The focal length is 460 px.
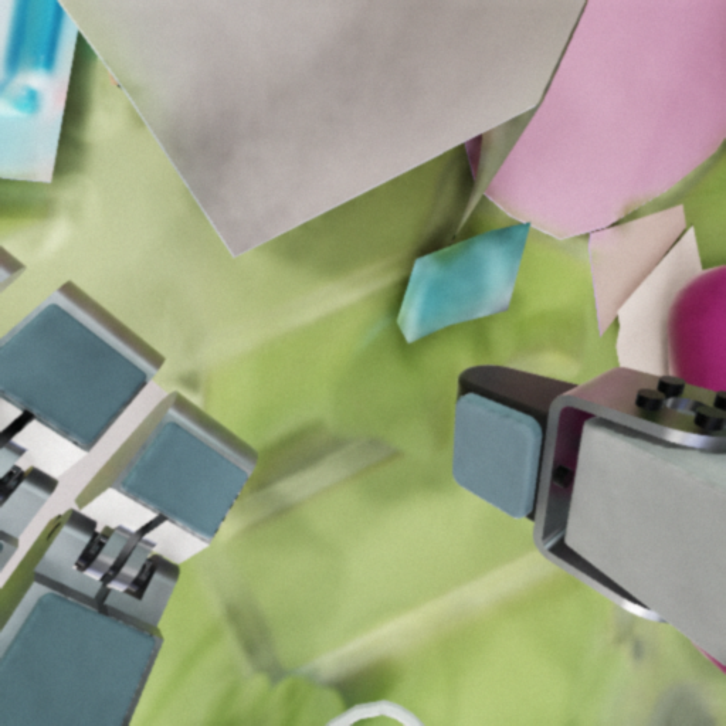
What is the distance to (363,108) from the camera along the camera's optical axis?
71 mm

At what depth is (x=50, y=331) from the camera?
85 millimetres

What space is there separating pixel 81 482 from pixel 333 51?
0.178m

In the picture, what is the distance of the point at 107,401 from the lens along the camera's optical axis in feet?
0.295

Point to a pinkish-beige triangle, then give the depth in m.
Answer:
(618,275), 0.175 m

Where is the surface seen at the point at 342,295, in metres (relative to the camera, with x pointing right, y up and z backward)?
(-0.008, 0.026, -0.178)

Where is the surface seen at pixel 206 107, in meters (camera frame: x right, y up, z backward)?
(-0.022, 0.037, -0.066)

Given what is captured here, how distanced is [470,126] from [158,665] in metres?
0.214

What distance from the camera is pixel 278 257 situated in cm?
17.8

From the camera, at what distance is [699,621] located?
0.217ft

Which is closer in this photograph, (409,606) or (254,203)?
(254,203)

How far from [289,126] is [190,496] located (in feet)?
0.241

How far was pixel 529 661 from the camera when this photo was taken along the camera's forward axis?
0.179 metres

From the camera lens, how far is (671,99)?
0.173 m

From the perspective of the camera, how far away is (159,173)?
17.8 cm

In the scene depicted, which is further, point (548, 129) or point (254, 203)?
point (548, 129)

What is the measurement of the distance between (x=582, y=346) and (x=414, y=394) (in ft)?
0.218

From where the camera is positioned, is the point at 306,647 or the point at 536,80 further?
the point at 306,647
